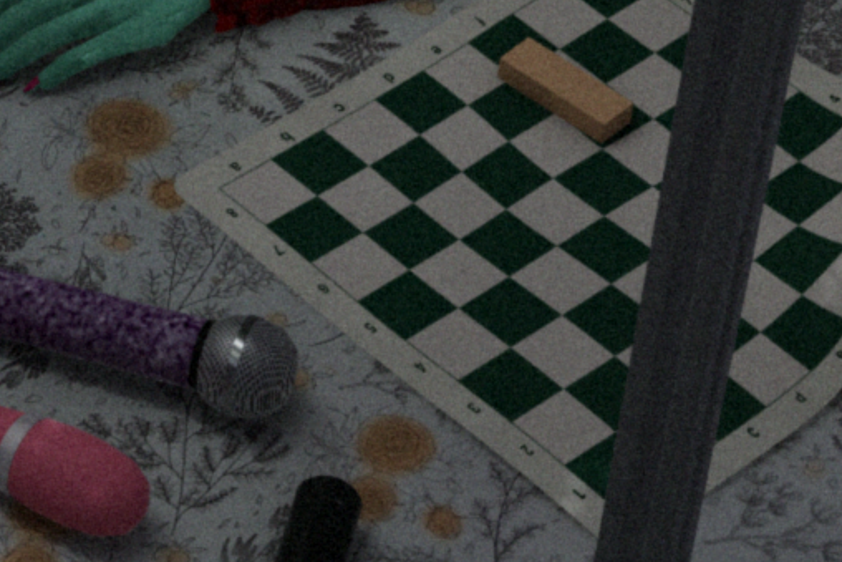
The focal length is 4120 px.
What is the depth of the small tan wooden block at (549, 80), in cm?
232.9
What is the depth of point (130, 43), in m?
2.286
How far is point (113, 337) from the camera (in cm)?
211.3
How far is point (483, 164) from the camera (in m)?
2.246
